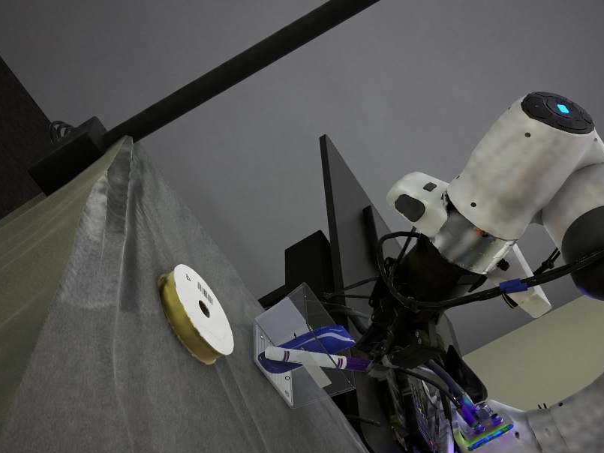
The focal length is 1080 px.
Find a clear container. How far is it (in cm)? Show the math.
Pixel: (302, 311)
Edges: (270, 308), (333, 395)
Span in pixels = sqrt((333 - 270)^2 + (395 - 308)^2) = 107 px
Real span: about 12.3 cm
Depth = focal length * real span / span in pixels = 1080 * 12.3 / 107 = 124.1 cm
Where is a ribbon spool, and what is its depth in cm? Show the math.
Pixel: (184, 304)
Edges: (170, 273), (219, 356)
Span in pixels = sqrt((219 - 170)^2 + (356 - 273)^2) = 96 px
Real span: about 9.3 cm
Depth = focal length * real span / span in pixels = 1080 * 9.3 / 96 = 104.6 cm
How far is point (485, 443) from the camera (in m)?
1.596
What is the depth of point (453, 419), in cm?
166.6
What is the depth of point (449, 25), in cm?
291.2
